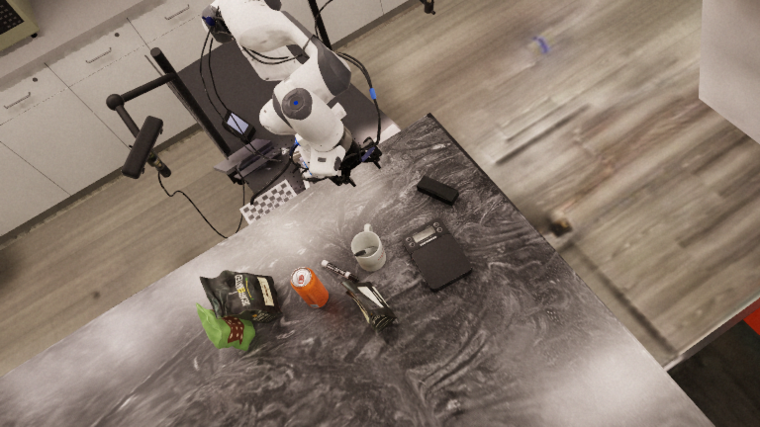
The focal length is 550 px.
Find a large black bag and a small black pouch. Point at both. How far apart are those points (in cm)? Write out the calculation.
Large black bag: at (228, 296), depth ~ 143.6 cm
Small black pouch: at (365, 298), depth ~ 137.7 cm
Gap in the image plane ~ 36.0 cm
Depth gap = 143.6 - 137.7 = 5.9 cm
Distance = sqrt(gap in the image plane**2 + depth gap**2) = sqrt(36.0**2 + 5.9**2) = 36.5 cm
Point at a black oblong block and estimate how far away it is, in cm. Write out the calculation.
Position in the image: (449, 197)
Opposite edges: (418, 181), (456, 199)
Apparent size = sqrt((456 - 418)**2 + (199 - 181)**2) = 42 px
Physical size ~ 12.5 cm
Distance from the camera = focal length * physical size / apparent size = 550 * 12.5 / 42 = 163.7 cm
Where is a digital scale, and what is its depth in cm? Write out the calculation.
Position in the image: (446, 254)
Opposite edges: (416, 266), (457, 242)
Apparent size = sqrt((457 - 416)**2 + (266 - 242)**2) = 48 px
Physical size ~ 13.0 cm
Distance from the camera = focal length * physical size / apparent size = 550 * 13.0 / 48 = 149.0 cm
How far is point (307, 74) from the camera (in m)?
1.186
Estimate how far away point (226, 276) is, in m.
1.458
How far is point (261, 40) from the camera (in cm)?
127.8
